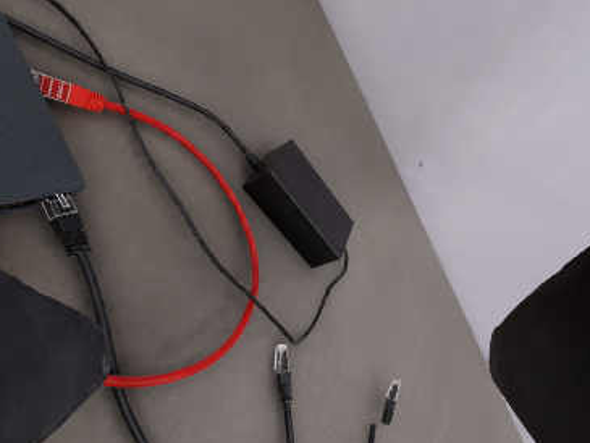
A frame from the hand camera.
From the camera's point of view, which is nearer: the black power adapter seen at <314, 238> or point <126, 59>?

point <126, 59>

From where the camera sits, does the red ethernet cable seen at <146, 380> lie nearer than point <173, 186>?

yes

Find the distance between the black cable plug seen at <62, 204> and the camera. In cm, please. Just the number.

23.7

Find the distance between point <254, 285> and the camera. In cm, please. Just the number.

31.8

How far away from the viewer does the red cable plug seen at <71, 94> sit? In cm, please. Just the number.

27.4

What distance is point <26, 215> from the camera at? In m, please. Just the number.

0.243

